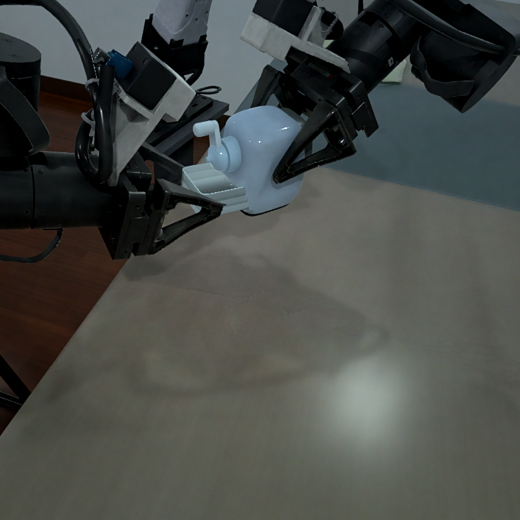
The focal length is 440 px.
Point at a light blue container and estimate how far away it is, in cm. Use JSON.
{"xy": [242, 144], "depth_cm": 37.6}
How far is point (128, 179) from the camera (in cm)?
32.0
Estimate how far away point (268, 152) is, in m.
0.375
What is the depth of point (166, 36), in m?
0.587
